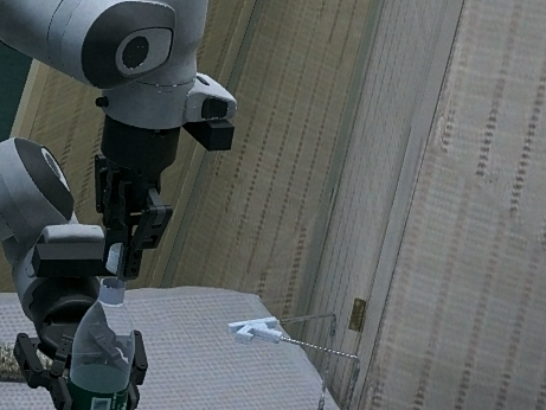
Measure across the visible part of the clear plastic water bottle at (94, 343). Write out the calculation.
Actual size ~ 6.3 cm
Endpoints: (73, 340), (134, 349)
Size in pixels = sqrt((134 - 73)**2 + (349 - 340)**2) = 62 px
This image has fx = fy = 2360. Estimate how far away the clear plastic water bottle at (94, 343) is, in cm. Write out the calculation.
Depth = focal length * actual size / size in pixels = 2360 * 6.3 / 62 = 239.8 cm
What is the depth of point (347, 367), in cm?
313.8
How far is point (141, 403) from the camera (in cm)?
294.7
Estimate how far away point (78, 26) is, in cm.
216.3
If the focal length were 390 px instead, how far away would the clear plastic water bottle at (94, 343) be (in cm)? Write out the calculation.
Depth = focal length * actual size / size in pixels = 390 * 6.3 / 62 = 39.6 cm
